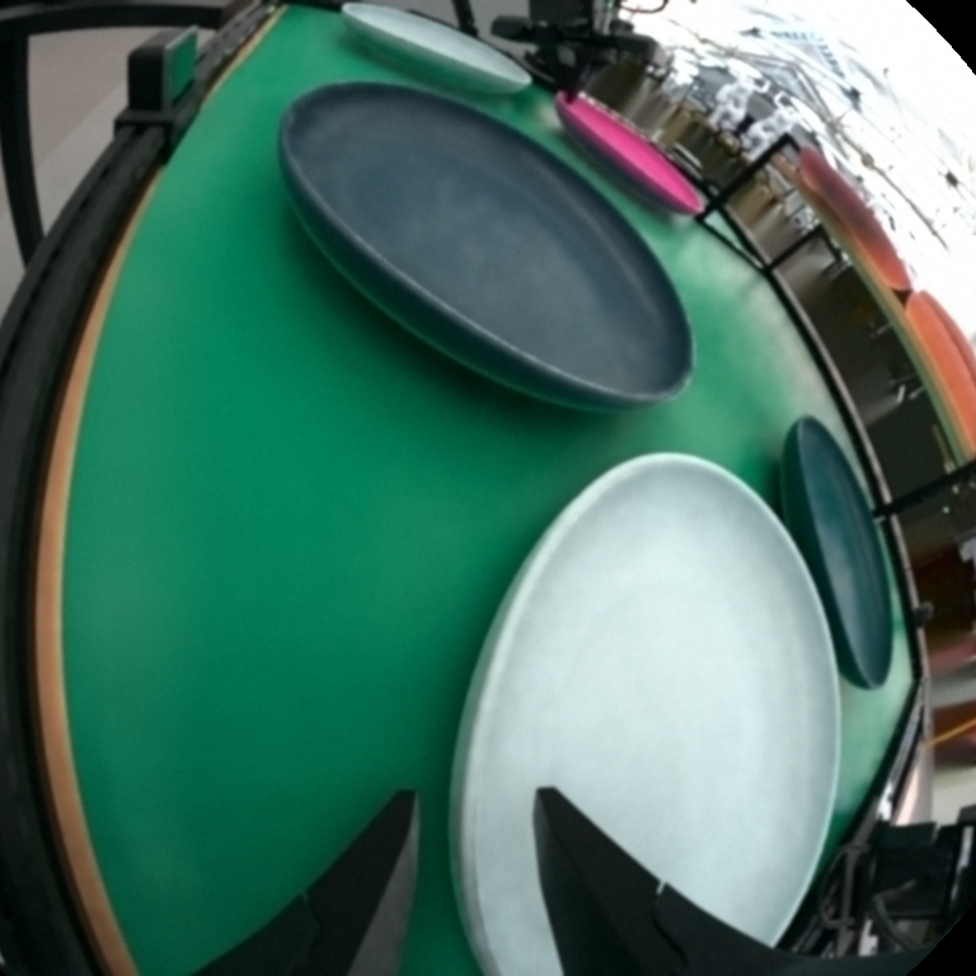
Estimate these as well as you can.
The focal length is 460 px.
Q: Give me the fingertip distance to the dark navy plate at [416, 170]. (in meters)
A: Looks like 0.235 meters.
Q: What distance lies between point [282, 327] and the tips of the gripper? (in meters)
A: About 0.131 meters from point [282, 327].
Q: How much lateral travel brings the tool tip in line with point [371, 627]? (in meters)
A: Roughly 0.024 meters to the left.
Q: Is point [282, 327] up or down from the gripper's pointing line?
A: Shift up.
